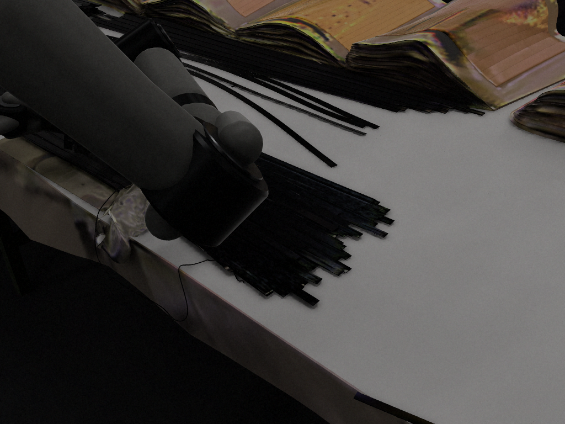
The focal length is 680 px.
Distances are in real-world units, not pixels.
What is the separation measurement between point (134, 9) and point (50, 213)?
90.9 cm

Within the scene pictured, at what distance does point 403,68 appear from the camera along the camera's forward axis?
1.445 metres

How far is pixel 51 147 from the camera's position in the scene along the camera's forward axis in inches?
50.95

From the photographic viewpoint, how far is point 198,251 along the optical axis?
1028 mm

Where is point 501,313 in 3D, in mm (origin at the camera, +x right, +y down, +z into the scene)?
(289, 134, 890)

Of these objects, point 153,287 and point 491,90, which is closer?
point 153,287

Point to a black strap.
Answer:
(342,113)

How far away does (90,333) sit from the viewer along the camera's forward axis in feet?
6.526

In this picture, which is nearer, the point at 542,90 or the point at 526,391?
the point at 526,391

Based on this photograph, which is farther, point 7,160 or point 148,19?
point 7,160

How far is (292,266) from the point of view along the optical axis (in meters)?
0.979

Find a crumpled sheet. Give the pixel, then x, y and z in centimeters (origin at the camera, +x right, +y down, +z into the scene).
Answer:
(132, 216), at (-24.2, 0.7, 108.8)

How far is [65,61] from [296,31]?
48.81 inches

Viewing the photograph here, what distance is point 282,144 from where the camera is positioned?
1285 millimetres

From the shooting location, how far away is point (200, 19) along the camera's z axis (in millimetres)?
1788

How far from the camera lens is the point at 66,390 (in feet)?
5.963

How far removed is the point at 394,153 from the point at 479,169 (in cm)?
15.4

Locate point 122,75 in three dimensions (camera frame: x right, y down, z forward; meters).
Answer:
(-0.110, -0.093, 0.461)

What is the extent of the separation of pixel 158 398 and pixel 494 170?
1082 mm

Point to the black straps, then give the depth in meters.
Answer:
(305,202), 1.111 meters
